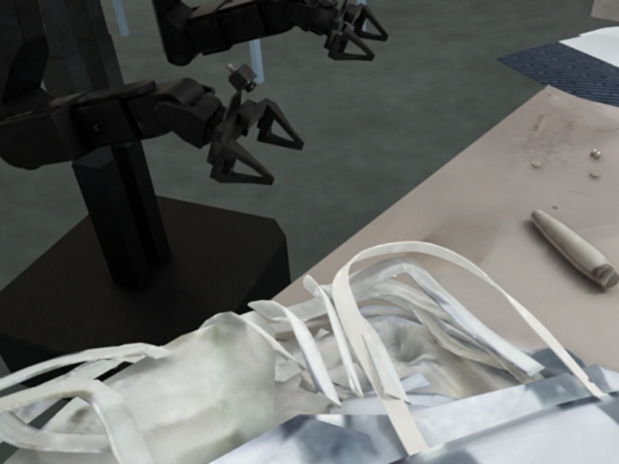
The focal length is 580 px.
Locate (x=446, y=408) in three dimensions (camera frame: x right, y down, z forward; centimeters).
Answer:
(9.5, 12.2, 40.1)

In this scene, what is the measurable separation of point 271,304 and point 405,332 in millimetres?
189

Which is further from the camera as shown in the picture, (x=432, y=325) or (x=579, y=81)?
(x=579, y=81)

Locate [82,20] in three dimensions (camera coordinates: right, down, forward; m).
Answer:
(-0.448, -0.417, 1.156)

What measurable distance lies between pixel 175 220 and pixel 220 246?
195 millimetres

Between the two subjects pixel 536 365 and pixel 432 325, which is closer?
pixel 536 365

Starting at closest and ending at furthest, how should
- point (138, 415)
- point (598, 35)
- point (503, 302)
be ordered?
1. point (138, 415)
2. point (503, 302)
3. point (598, 35)

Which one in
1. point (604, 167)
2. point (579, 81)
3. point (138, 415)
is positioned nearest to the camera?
point (138, 415)

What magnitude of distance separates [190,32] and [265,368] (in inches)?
40.52

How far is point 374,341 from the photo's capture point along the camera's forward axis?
1.436 feet

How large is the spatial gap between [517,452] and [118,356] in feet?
0.910

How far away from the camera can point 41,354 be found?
4.462ft

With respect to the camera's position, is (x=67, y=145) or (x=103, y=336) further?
(x=103, y=336)

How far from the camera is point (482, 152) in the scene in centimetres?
94.0

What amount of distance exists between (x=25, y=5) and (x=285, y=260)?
3.092ft

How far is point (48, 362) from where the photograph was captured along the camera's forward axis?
40.3cm

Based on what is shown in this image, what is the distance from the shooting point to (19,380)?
379mm

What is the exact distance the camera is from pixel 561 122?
1004mm

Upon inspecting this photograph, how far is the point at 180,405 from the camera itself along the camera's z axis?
39.6cm

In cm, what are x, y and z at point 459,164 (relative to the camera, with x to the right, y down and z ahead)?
(23.6, -10.6, 91.4)

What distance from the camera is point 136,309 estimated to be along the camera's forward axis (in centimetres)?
141.0

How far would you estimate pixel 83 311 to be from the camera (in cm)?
141.5

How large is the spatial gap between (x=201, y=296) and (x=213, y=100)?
710mm
